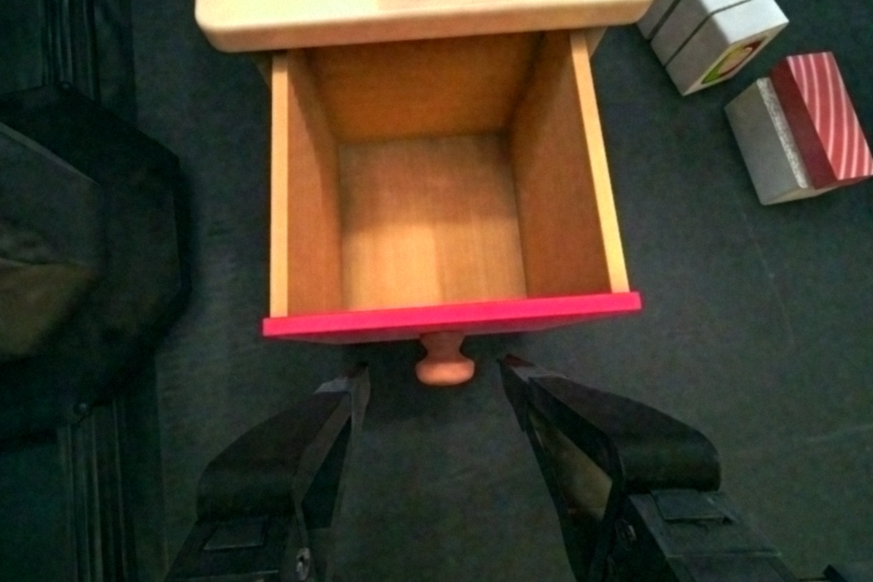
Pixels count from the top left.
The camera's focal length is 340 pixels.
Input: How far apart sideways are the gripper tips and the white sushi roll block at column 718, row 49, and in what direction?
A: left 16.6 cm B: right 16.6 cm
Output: B
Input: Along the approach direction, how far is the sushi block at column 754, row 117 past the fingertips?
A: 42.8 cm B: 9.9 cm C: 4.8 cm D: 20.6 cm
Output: B
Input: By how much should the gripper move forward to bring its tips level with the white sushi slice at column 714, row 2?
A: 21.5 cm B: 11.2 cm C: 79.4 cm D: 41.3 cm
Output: B
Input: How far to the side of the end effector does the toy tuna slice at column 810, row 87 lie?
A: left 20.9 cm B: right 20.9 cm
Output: B
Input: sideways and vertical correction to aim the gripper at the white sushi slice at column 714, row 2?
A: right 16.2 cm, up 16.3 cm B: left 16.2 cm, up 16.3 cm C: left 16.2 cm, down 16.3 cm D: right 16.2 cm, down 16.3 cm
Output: A
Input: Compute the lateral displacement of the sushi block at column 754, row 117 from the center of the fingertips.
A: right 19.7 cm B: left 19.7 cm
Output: A
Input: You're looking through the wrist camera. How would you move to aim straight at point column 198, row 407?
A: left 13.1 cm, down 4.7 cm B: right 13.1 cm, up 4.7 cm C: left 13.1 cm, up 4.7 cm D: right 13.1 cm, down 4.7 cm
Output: A
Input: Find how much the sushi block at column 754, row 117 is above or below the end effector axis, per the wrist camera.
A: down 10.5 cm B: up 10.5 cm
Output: B
